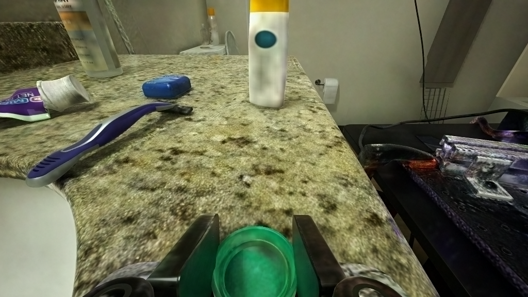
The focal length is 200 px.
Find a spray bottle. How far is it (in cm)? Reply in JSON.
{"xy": [90, 18], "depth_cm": 30.5}
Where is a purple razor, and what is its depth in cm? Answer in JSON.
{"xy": [63, 164], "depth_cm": 12.0}
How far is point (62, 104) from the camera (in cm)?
20.6
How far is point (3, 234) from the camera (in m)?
0.177
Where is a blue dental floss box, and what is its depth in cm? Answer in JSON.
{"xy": [168, 86], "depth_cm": 24.1}
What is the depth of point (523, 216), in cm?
22.7
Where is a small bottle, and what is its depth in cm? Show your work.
Position in the image: (262, 93)
Edge pixels: (248, 60), (287, 60)
Apparent size = 287 - 248 = 39 px
Physical size ≈ 4.0 cm
Distance = focal length * physical size / apparent size = 200 * 4.0 / 39 = 20.5 cm
